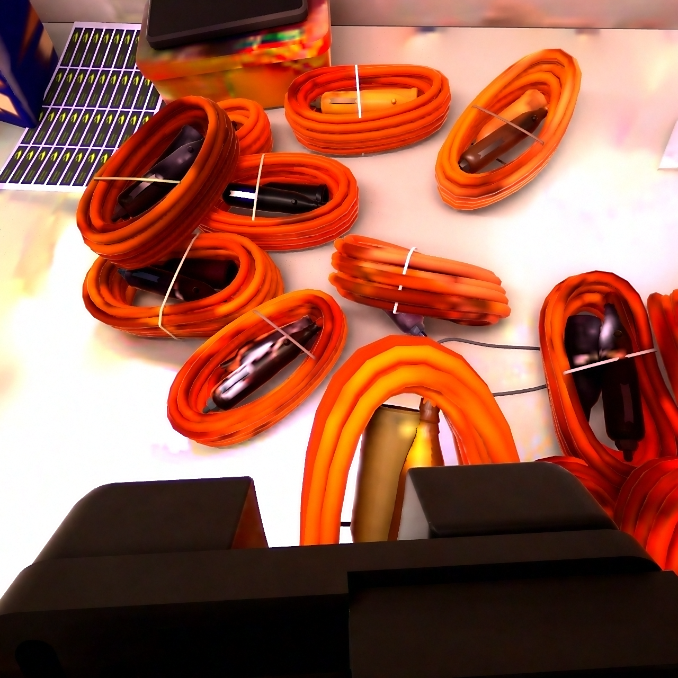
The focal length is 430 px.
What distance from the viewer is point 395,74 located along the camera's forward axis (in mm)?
387

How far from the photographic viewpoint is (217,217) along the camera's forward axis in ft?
1.131

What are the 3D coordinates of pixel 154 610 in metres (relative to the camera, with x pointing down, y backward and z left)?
(0.022, -0.035, 0.015)

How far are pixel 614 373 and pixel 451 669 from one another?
28.6 centimetres

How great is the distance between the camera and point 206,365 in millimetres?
311

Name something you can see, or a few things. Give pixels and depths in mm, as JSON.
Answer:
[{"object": "orange coil", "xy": [341, 425], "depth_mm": 154}]

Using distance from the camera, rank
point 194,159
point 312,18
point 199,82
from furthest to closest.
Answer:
point 199,82 → point 312,18 → point 194,159

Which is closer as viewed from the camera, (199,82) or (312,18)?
(312,18)

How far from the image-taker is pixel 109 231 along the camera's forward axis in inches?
12.04

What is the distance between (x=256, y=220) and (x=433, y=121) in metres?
0.181

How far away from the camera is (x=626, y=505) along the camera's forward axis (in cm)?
21.8

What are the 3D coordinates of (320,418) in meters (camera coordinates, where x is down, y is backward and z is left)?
(0.030, -0.162, 0.007)

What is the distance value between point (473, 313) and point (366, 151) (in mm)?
201

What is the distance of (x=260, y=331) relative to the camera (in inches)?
12.98

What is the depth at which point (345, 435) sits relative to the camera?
15.0 cm

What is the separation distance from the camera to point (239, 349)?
0.310 meters

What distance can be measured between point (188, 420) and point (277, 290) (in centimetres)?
12.4

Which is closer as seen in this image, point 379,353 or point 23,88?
point 379,353
